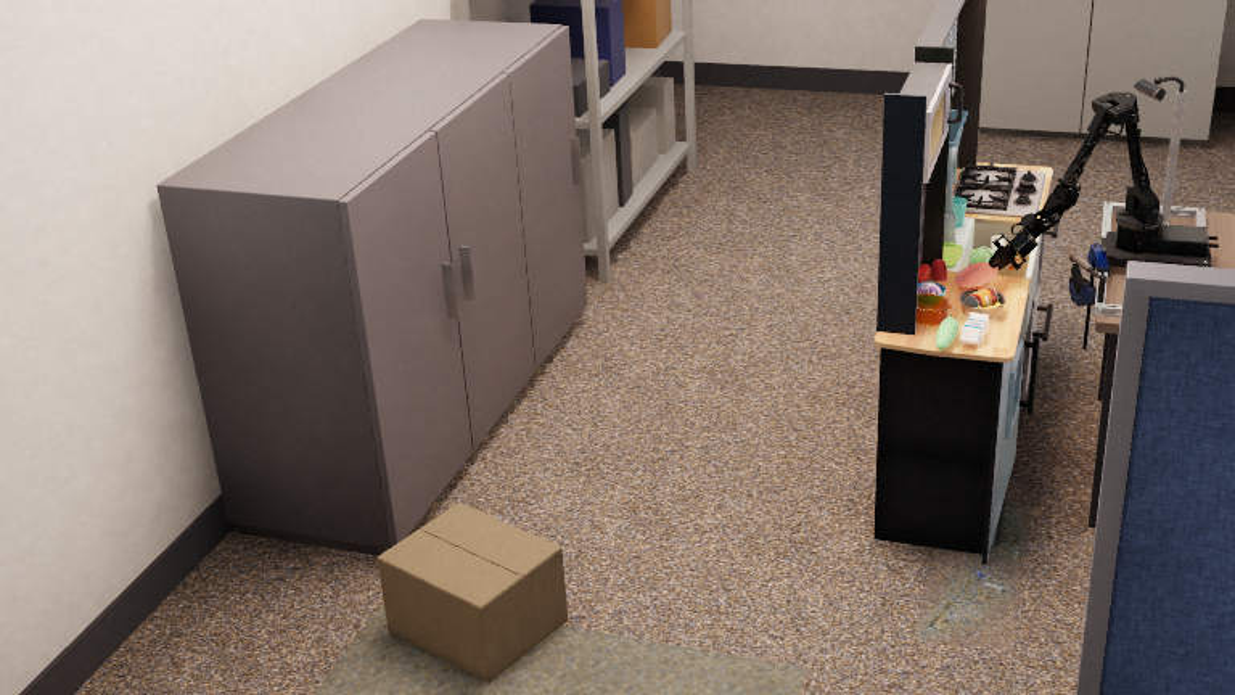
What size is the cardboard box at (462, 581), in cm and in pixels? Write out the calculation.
Real size ≈ 38.3 cm
Endpoints: (394, 546), (554, 630)
Size in pixels = √((554 − 394)² + (630 − 546)²) = 181 px
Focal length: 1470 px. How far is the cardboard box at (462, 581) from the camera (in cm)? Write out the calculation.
Depth = focal length × real size ÷ size in pixels = 1470 × 38.3 ÷ 181 = 311.1 cm
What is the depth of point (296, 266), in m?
3.085
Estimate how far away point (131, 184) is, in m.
3.068
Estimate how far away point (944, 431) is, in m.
3.192
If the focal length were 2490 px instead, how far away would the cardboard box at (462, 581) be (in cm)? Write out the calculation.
Depth = focal length × real size ÷ size in pixels = 2490 × 38.3 ÷ 181 = 526.9 cm
